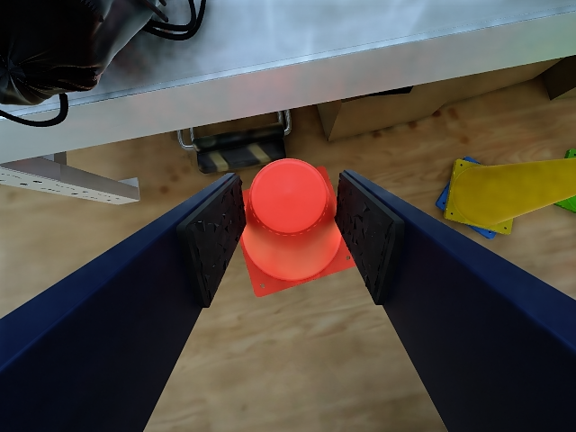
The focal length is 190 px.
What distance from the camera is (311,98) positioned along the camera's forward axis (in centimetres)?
20.4

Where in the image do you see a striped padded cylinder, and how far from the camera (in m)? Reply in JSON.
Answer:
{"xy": [214, 149], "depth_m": 0.382}

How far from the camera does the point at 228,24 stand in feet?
0.54

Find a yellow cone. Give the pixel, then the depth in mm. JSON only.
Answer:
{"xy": [536, 184], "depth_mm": 277}

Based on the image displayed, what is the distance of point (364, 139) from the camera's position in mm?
416

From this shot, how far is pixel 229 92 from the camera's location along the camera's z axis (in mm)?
176

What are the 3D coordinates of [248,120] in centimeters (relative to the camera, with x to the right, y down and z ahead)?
(-8.8, -21.5, 42.7)

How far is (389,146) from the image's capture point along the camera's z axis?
414mm

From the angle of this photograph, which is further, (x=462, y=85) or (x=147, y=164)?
(x=147, y=164)

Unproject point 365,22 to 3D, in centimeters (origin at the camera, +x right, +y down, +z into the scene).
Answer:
(6.6, -16.5, 16.3)

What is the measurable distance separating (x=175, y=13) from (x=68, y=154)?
1.552ft

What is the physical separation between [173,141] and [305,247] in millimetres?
470

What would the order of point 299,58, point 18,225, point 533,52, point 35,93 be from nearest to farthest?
point 35,93 → point 299,58 → point 533,52 → point 18,225

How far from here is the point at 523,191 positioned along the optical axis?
0.29 metres

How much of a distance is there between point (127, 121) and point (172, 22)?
0.10 meters

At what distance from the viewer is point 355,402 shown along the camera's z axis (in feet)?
1.18

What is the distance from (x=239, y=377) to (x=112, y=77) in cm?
48.0

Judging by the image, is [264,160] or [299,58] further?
[264,160]

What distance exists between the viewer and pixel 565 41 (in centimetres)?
19.2
